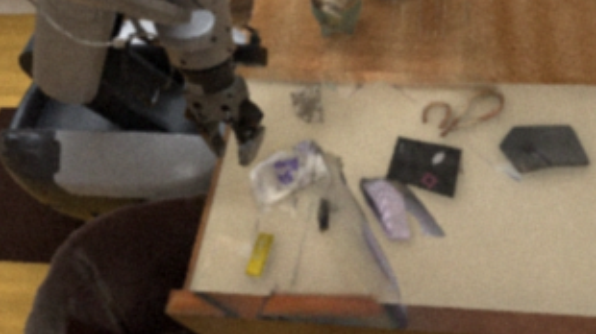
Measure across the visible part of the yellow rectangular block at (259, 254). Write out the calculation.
True size: about 6.2 cm
Edge pixels: (252, 276), (267, 232)
Apparent size = sqrt((267 - 252)^2 + (276 - 232)^2) = 46 px
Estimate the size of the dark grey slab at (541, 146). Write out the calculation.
True size: about 10.8 cm
Edge pixels: (502, 151), (580, 143)
Apparent size = sqrt((580 - 502)^2 + (151 - 143)^2) = 78 px
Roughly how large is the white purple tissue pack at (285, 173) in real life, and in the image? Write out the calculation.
True size: about 11.2 cm
Edge pixels: (252, 191), (320, 155)
Apparent size = sqrt((320 - 252)^2 + (191 - 155)^2) = 77 px
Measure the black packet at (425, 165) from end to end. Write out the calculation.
True size: about 9.6 cm
Edge pixels: (392, 157), (457, 173)
Apparent size = sqrt((457 - 392)^2 + (173 - 157)^2) = 67 px
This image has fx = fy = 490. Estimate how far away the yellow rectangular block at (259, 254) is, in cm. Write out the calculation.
Distance from the camera = focal length * true size / apparent size = 490 * 6.2 / 46 = 66.0 cm
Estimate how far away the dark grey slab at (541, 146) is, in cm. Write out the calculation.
Distance from the camera = focal length * true size / apparent size = 490 * 10.8 / 78 = 67.8 cm
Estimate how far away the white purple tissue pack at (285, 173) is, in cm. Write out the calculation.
Distance from the camera = focal length * true size / apparent size = 490 * 11.2 / 77 = 71.3 cm
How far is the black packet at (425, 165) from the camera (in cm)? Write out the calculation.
Distance from the camera = focal length * true size / apparent size = 490 * 9.6 / 67 = 70.2 cm
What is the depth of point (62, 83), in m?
1.18
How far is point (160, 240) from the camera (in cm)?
129.6
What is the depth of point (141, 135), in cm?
126.0
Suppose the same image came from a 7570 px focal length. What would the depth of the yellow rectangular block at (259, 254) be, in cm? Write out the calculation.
Distance from the camera = focal length * true size / apparent size = 7570 * 6.2 / 46 = 1020.3 cm
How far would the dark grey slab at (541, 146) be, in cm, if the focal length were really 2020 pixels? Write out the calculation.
Distance from the camera = focal length * true size / apparent size = 2020 * 10.8 / 78 = 279.7 cm
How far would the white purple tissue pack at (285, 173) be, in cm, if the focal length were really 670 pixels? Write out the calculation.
Distance from the camera = focal length * true size / apparent size = 670 * 11.2 / 77 = 97.5 cm
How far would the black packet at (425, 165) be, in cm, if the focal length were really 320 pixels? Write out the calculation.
Distance from the camera = focal length * true size / apparent size = 320 * 9.6 / 67 = 45.9 cm
